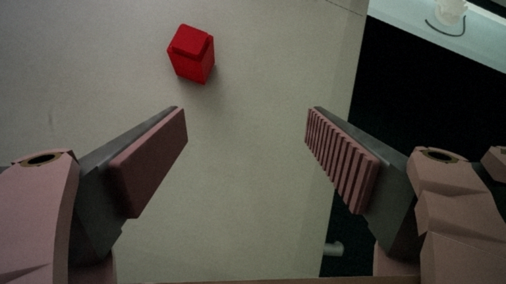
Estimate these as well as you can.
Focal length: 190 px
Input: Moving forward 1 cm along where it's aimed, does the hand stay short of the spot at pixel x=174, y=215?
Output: yep
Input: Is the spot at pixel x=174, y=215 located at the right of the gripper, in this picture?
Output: nope
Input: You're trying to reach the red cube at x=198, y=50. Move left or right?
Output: Left, as far as I can tell.
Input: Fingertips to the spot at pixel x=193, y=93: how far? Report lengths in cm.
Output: 12.0 cm in a straight line.
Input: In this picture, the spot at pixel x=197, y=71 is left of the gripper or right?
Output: Should be left.
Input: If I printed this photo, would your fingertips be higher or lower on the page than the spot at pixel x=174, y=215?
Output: In the photo, the fingertips appear higher than the spot at pixel x=174, y=215.
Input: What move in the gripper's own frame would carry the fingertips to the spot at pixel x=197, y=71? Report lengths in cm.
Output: Move 4.7 cm to the left, 1.9 cm up and 9.4 cm forward.
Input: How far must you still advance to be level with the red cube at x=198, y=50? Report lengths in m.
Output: Around 0.083 m to go.
